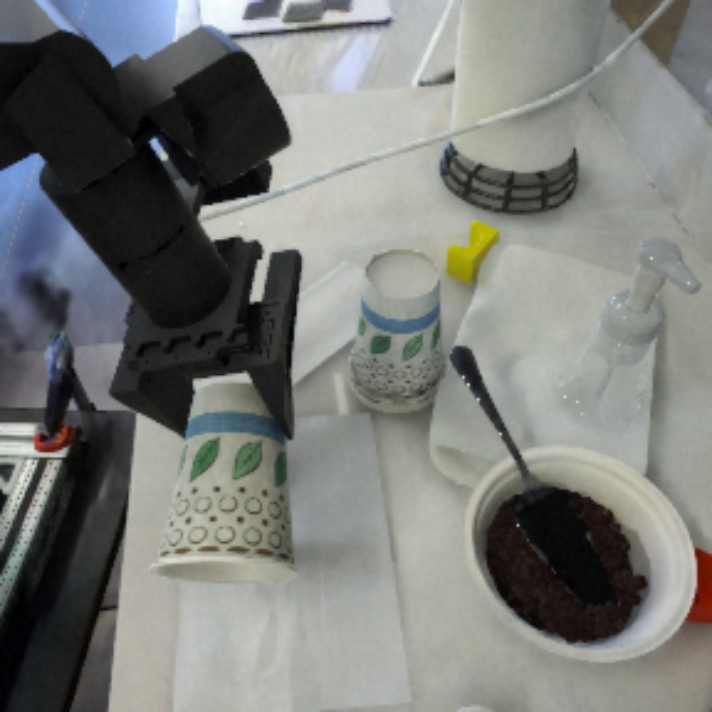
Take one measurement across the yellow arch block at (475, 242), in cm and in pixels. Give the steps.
Actual size ≈ 6.7 cm
Edges: (454, 276), (487, 225)
Size in pixels = √((487 − 454)² + (276 − 225)²) = 61 px
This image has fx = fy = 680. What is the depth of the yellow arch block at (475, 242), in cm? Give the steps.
Depth = focal length × actual size / size in pixels = 680 × 6.7 / 61 = 74.7 cm
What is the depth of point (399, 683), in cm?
45.9
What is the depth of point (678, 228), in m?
0.778
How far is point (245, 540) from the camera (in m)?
0.389
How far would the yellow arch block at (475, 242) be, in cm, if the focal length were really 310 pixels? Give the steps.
Depth = focal length × actual size / size in pixels = 310 × 6.7 / 61 = 34.0 cm
